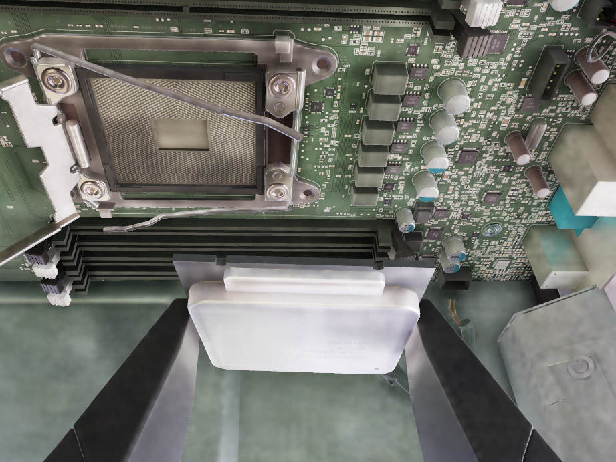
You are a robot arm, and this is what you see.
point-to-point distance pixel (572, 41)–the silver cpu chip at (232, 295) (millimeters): 140
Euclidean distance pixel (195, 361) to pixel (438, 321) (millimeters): 50
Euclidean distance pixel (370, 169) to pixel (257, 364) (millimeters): 100
